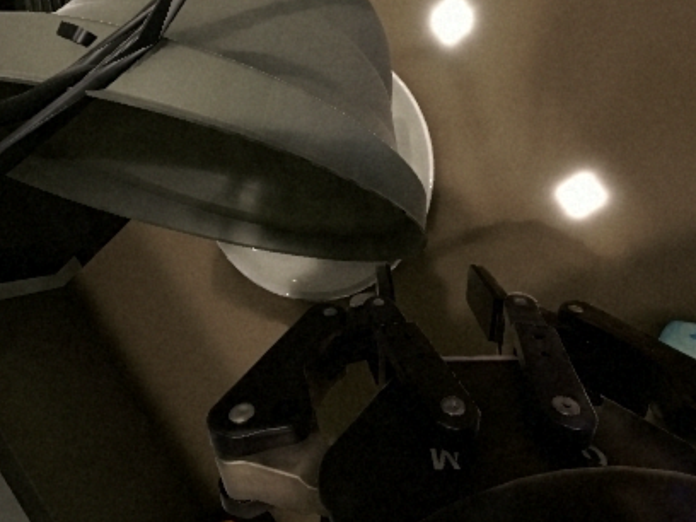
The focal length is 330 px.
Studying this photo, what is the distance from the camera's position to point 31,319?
38.2 cm

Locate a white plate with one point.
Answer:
[285, 272]

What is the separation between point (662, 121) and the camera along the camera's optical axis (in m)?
0.196

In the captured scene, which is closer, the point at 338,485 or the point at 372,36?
the point at 338,485

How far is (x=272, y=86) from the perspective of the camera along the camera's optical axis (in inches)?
3.64

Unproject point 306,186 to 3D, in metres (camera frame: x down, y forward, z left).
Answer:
(-0.063, 0.275, 0.031)

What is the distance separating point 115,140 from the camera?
216 mm

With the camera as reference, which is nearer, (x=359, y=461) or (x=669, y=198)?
(x=359, y=461)

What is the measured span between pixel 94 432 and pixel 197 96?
16.28 inches

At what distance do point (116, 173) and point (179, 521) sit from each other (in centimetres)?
36.4

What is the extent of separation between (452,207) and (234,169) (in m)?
0.177

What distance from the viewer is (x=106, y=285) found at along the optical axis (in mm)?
397

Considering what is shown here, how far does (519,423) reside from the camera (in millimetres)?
75

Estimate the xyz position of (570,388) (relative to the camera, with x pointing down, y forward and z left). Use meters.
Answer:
(0.030, 0.075, -0.054)

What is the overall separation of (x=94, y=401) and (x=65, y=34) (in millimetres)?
409

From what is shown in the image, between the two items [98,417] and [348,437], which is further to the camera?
[98,417]

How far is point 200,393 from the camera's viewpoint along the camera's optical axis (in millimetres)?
375

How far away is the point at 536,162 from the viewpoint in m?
0.227
